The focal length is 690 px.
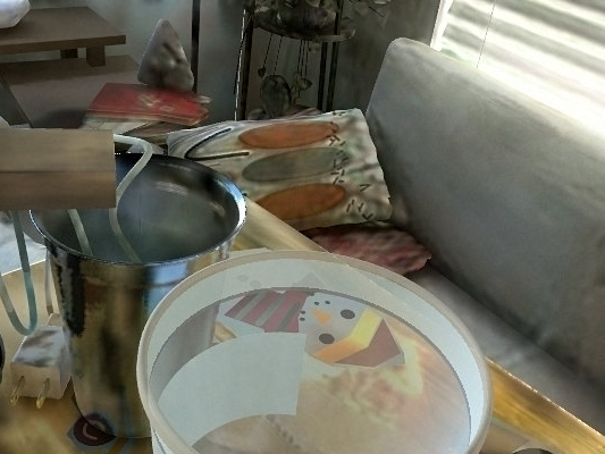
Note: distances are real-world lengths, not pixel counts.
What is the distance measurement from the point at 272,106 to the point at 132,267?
5.265 feet

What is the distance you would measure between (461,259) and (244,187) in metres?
0.45

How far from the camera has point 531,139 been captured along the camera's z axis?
125.1 cm

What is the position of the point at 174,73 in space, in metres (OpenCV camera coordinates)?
(-0.303, -0.364, 1.644)

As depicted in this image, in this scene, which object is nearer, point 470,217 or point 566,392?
point 566,392

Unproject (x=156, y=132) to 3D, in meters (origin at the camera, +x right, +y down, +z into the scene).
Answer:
(-0.321, -0.208, 1.524)

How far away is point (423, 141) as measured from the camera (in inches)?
55.81

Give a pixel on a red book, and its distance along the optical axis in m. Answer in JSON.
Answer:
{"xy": [122, 93], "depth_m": 1.620}

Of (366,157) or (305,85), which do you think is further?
(305,85)

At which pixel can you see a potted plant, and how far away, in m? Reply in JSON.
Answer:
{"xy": [314, 15], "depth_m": 1.625}

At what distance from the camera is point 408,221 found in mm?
1459

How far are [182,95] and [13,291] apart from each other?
4.210ft

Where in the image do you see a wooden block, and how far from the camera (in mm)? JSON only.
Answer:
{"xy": [13, 179], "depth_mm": 210}

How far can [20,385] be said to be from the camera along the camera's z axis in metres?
0.36

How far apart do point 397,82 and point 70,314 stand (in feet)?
4.15

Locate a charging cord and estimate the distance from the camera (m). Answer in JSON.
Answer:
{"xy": [17, 326], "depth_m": 0.327}

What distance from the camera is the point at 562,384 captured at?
1.18 meters

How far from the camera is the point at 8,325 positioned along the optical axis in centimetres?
41.0

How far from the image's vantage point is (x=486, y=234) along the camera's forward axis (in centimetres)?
130.8

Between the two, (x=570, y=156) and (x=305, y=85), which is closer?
(x=570, y=156)

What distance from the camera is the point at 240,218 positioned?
31.5cm
